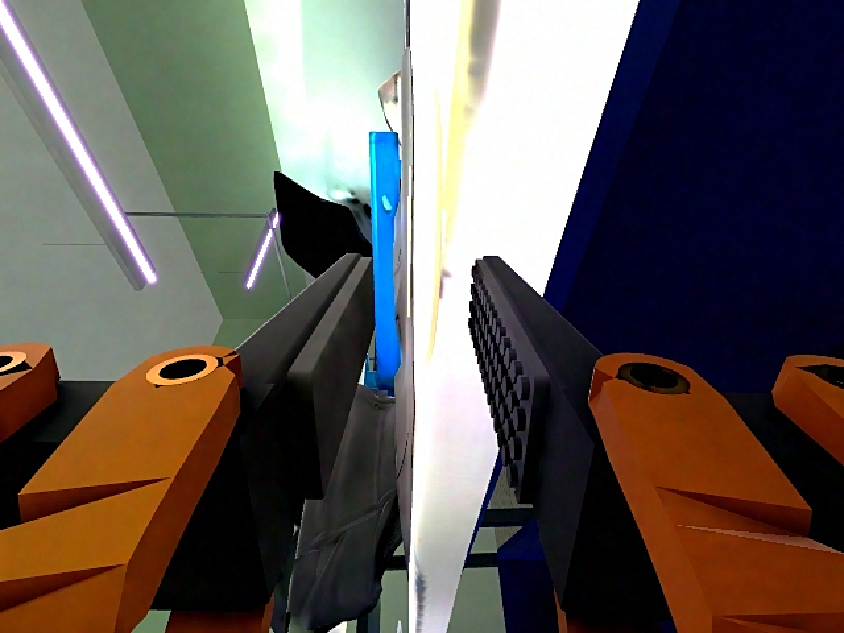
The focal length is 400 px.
Fingers up or down in cam image for the spot at 405,61	up
fingertip-to-spot at 646,12 lateral offset (inches; use signs: + is right)	2.7
end effector tip to the spot at 708,17 distance (inches)	16.0
camera depth of the spot at 405,61 (inches)	15.7
the spot at 646,12 ahead of fingertips along the approach axis (inches)	1.9
the spot at 405,61 sideways distance from gripper (inches; use signs: + is right)	-0.8
